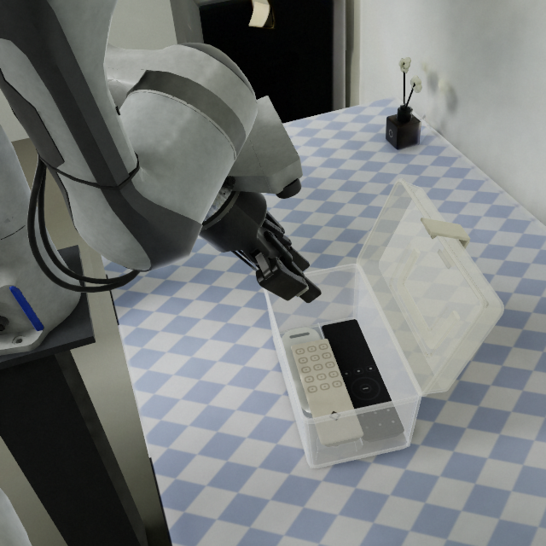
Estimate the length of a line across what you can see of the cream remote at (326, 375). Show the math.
Actual span ≈ 4.4 cm
Opposite edges: (302, 383), (340, 371)
Span in pixels = sqrt((340 - 302)^2 + (383 - 371)^2) = 40 px
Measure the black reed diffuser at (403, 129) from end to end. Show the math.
Actual span ≈ 7.6 cm
Opposite edges: (403, 103), (403, 149)
Span in pixels = 149 - 103 = 46 px
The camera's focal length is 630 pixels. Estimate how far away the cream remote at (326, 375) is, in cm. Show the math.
Depth = focal length * actual span / span in pixels = 630 * 4.4 / 40 = 69.3 cm
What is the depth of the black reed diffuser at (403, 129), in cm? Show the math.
Depth = focal length * actual span / span in pixels = 630 * 7.6 / 46 = 104.1 cm
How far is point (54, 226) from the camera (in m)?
2.25
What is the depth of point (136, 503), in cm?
141.7
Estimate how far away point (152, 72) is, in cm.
46.8
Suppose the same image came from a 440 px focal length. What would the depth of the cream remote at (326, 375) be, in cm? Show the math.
Depth = focal length * actual span / span in pixels = 440 * 4.4 / 40 = 48.4 cm
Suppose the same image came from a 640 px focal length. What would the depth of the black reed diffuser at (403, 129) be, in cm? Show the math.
Depth = focal length * actual span / span in pixels = 640 * 7.6 / 46 = 105.7 cm
